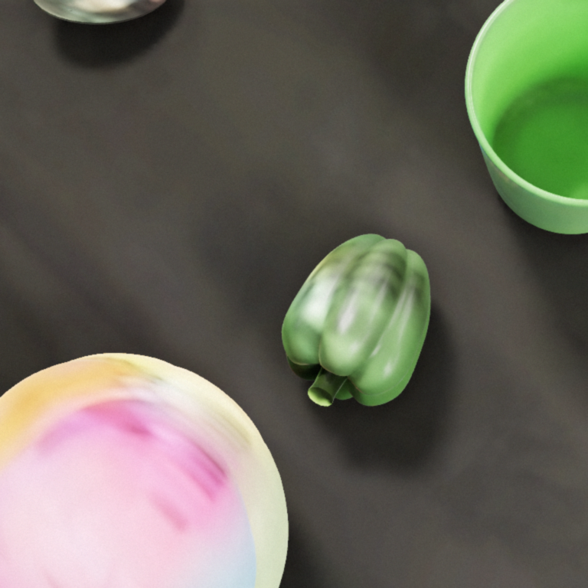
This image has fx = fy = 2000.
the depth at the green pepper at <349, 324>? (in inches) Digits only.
24.9

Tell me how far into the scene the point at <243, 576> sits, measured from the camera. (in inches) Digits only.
23.1

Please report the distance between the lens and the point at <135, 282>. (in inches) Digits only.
27.1

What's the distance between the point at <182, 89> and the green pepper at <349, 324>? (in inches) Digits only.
4.8

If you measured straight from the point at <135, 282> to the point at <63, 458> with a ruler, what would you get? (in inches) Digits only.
5.0

